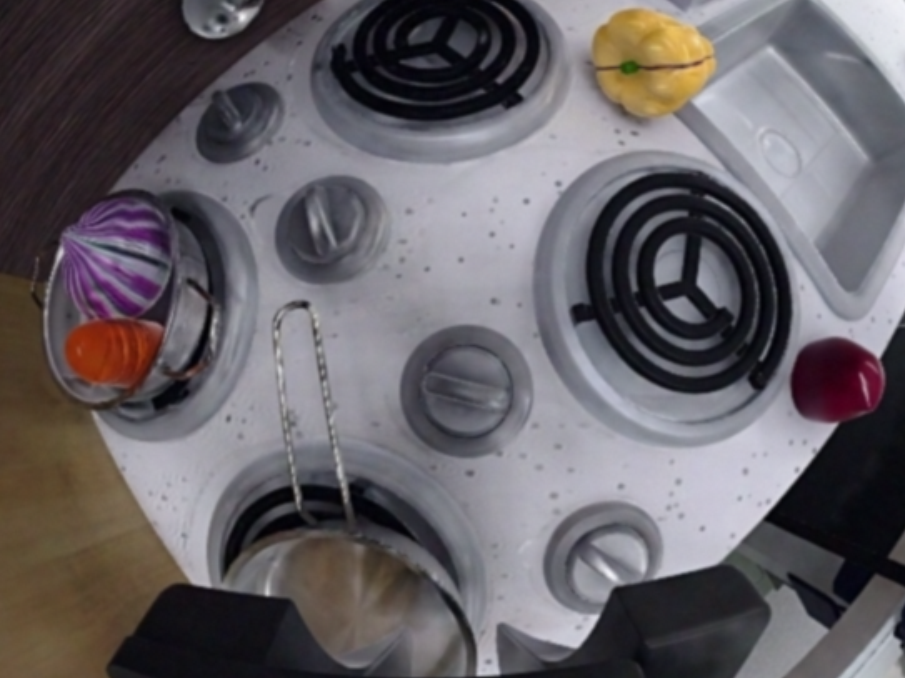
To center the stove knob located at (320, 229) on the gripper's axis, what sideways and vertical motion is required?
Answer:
left by 53 millimeters; up by 138 millimeters
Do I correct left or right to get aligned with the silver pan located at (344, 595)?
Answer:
left
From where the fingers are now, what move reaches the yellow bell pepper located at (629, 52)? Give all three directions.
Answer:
right by 76 millimeters; up by 222 millimeters; forward by 70 millimeters
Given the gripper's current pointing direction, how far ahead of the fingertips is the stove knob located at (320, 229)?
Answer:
69 millimeters
